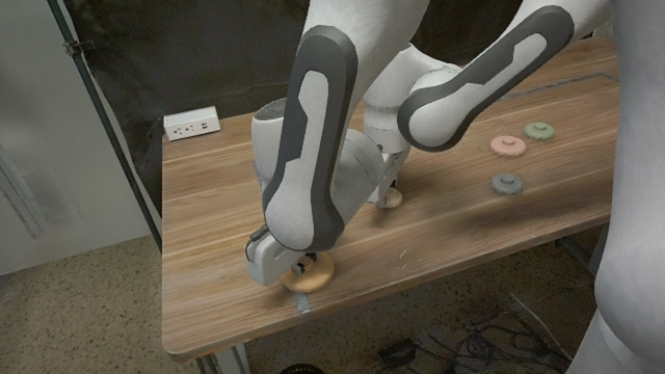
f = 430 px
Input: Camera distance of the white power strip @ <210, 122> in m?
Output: approximately 1.14 metres
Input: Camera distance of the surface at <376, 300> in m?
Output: approximately 1.74 metres
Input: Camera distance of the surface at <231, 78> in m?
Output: approximately 1.17 metres
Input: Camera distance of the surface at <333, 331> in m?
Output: approximately 1.64 metres
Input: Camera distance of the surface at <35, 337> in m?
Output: approximately 1.73 metres
